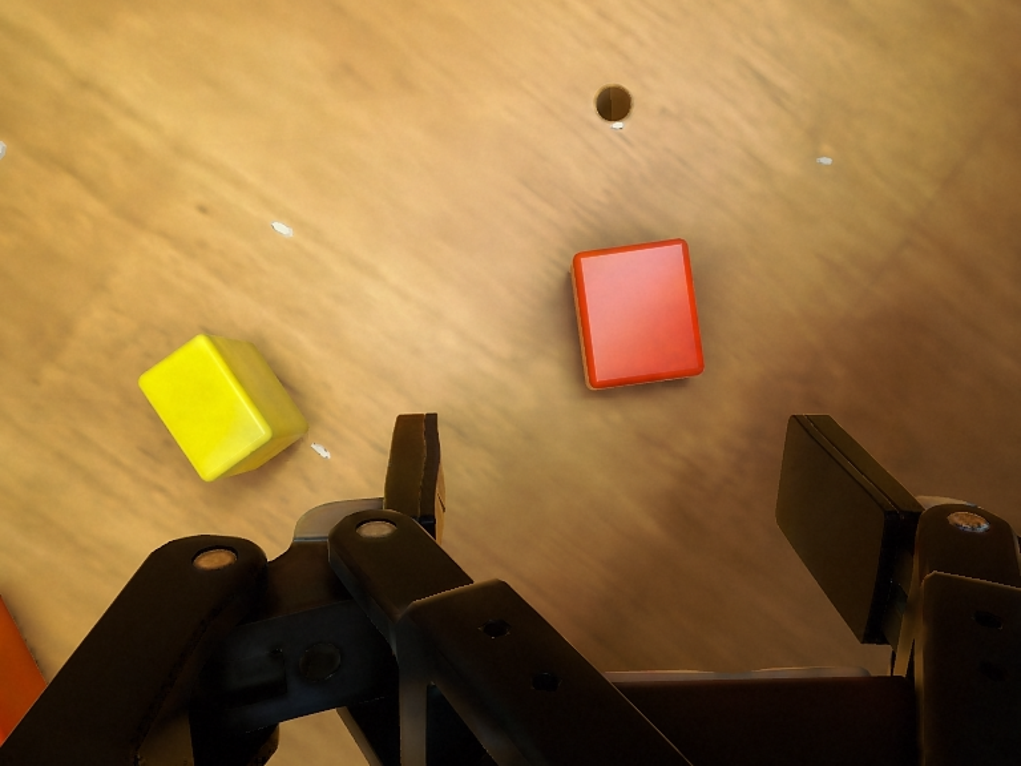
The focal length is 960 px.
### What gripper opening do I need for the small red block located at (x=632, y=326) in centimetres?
2.9

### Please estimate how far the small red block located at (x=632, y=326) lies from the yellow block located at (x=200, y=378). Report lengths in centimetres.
9.9

